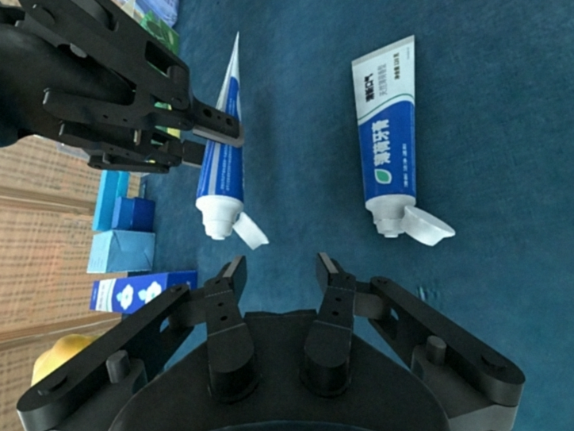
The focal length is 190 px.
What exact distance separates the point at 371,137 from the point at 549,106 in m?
0.117

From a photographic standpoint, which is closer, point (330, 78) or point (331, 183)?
point (331, 183)

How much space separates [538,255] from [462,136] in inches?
3.94

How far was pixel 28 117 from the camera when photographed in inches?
4.45

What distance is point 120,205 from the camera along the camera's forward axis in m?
0.350

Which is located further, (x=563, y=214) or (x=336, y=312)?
(x=563, y=214)

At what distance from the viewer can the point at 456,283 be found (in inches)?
5.59

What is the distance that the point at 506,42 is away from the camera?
0.155 meters

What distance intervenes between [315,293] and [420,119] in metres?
0.194

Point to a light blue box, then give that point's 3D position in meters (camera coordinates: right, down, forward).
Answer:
[109, 249], at (-0.296, 0.057, 0.313)

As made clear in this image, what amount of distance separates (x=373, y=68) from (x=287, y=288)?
0.248m

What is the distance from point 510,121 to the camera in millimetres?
145

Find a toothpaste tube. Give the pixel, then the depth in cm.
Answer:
(380, 167), 15.2 cm

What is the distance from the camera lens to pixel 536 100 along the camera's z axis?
14.0 centimetres

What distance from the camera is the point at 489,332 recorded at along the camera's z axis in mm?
129

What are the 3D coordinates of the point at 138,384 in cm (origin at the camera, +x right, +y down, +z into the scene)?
(-4.8, 5.5, 6.0)

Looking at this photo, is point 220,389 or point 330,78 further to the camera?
point 330,78

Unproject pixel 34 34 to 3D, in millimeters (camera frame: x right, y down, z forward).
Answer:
(-108, -77, 82)

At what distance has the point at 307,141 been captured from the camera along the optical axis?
9.24 inches
